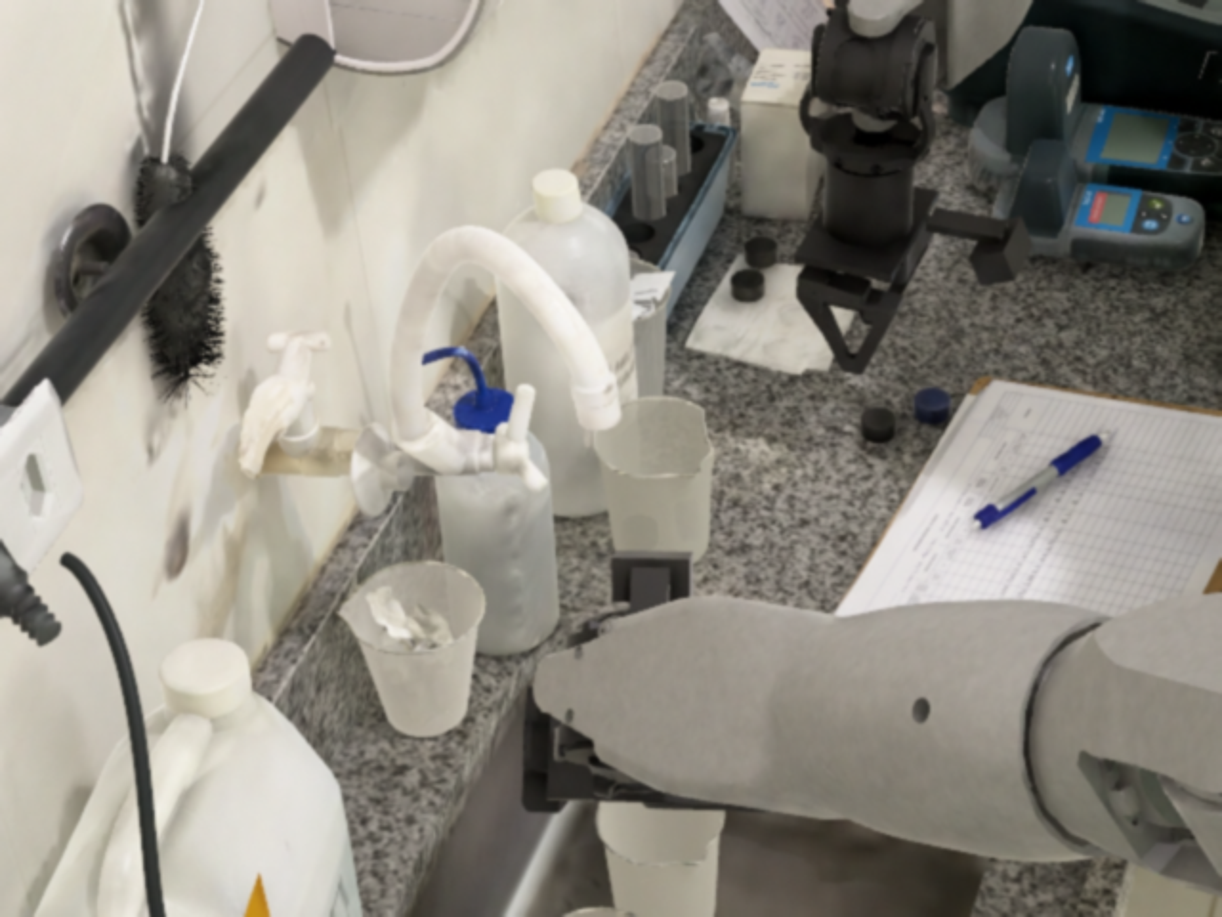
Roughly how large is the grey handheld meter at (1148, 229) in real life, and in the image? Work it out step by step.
Real size ≈ 9.9 cm
Endpoints: (1065, 219), (1202, 236)
Size in the image = √((1202 − 1065)² + (236 − 219)²) = 138 px
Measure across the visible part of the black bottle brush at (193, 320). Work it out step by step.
Real size ≈ 4.2 cm
Endpoints: (147, 326), (225, 317)
Size in the image = √((225 − 147)² + (326 − 317)²) = 79 px
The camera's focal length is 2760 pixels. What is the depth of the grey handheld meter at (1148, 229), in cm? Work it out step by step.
Distance = focal length × real size / size in the image = 2760 × 9.9 / 138 = 198.0 cm
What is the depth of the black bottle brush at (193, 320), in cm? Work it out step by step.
Distance = focal length × real size / size in the image = 2760 × 4.2 / 79 = 146.7 cm
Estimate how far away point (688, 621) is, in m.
1.243
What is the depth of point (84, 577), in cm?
118.1
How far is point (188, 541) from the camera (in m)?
1.506
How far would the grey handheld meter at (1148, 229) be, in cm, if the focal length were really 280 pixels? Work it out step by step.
Distance = focal length × real size / size in the image = 280 × 9.9 / 138 = 20.1 cm
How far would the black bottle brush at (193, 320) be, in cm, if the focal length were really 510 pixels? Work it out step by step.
Distance = focal length × real size / size in the image = 510 × 4.2 / 79 = 27.1 cm
